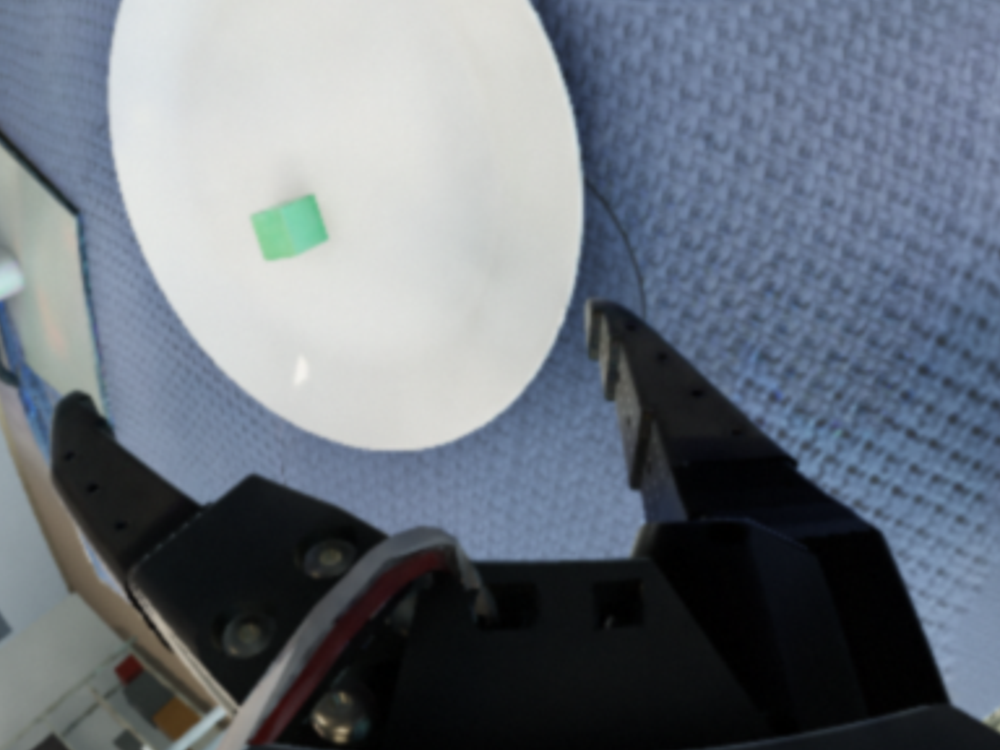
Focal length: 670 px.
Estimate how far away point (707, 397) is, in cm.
9.2
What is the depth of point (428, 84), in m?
0.22
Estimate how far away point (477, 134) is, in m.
0.22
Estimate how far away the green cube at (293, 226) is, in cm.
27.2
